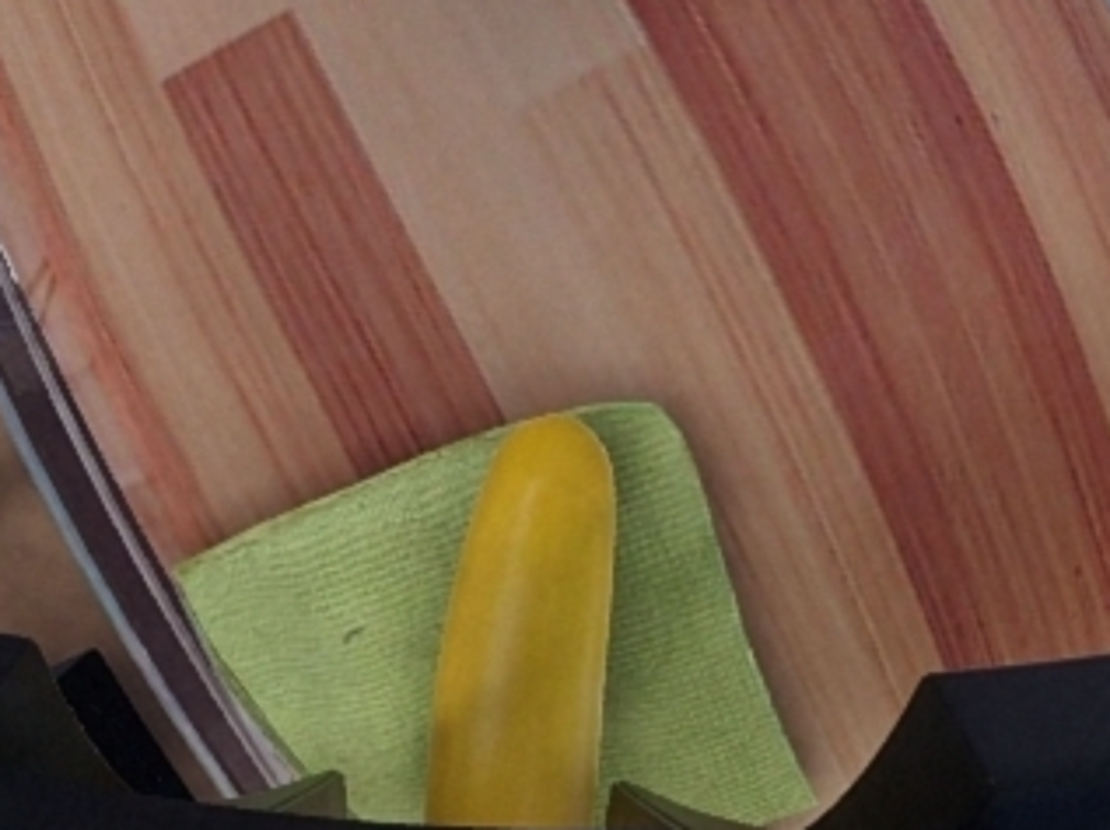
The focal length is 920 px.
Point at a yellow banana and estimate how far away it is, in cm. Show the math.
Position in the image: (540, 530)
Edges: (445, 616), (609, 628)
Size in pixels = √((609 - 445)² + (628 - 616)²) = 164 px
Actual size ≈ 2.7 cm
Distance from the camera = focal length · actual size / size in pixels = 920 · 2.7 / 164 = 15.1 cm
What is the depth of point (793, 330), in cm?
17.4
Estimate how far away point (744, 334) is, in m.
0.174
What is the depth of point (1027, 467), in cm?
17.5
